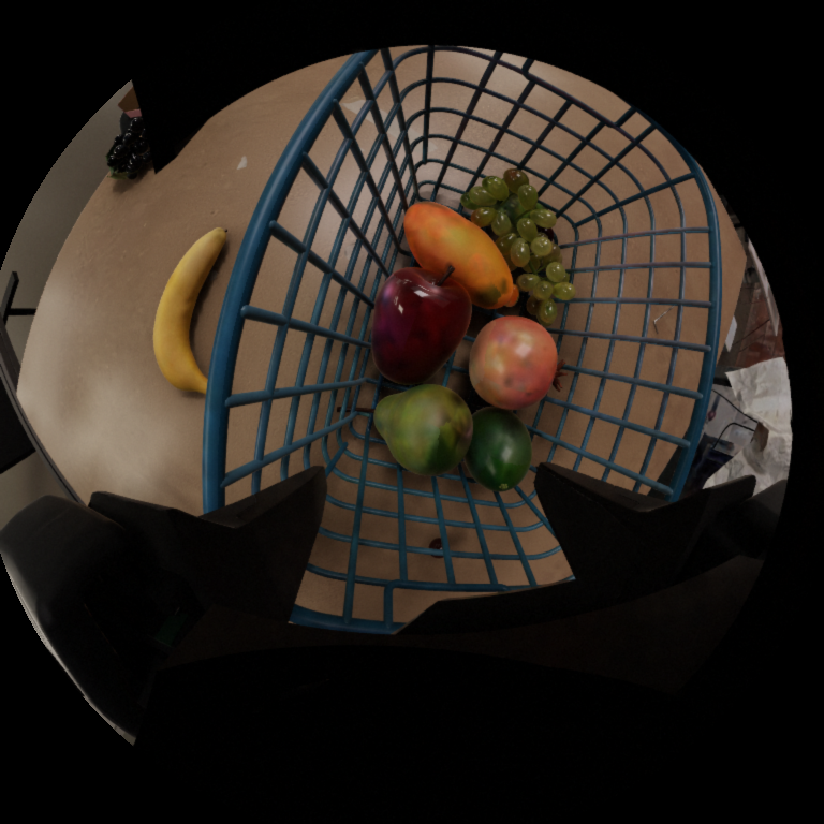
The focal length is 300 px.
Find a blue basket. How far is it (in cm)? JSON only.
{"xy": [218, 440], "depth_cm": 8.5}
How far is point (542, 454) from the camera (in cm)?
30.3
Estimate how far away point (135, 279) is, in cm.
20.3
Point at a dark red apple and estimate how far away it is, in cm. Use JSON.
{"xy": [435, 309], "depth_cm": 17.8}
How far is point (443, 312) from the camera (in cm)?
18.0
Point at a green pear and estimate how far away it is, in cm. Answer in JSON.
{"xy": [424, 431], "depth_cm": 19.7}
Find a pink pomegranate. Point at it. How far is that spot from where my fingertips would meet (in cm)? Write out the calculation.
Where the fingertips would meet: at (434, 481), depth ≈ 11.0 cm
Pink pomegranate: at (498, 374), depth ≈ 20.5 cm
Forward = object depth - fingertip depth = 20.5 - 11.0 = 9.5 cm
Right of the fingertips ≈ 5.3 cm
Down from the fingertips ≈ -5.2 cm
Distance = sqrt(forward^2 + right^2 + down^2) = sqrt(9.5^2 + 5.3^2 + (-5.2)^2) = 12.1 cm
